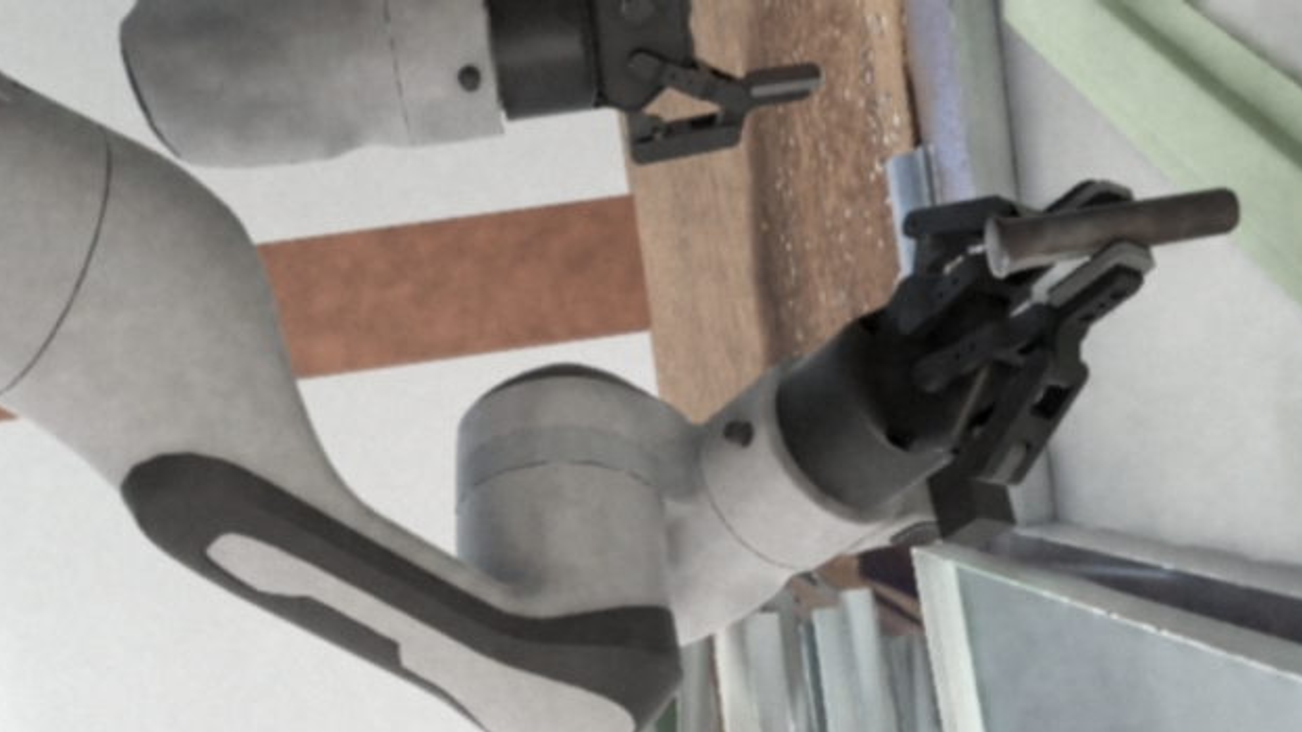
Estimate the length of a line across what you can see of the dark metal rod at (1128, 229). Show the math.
Actual size ≈ 9.7 cm
Opposite edges: (986, 248), (1239, 215)
Size in pixels = √((1239 − 986)² + (248 − 215)²) = 255 px
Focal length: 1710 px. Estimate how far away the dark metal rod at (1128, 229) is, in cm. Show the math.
Depth = focal length × actual size / size in pixels = 1710 × 9.7 / 255 = 65.0 cm
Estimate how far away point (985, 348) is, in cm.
68.3
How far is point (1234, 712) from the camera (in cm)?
74.7
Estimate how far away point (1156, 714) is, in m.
0.847
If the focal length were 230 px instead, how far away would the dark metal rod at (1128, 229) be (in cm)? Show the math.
Depth = focal length × actual size / size in pixels = 230 × 9.7 / 255 = 8.7 cm
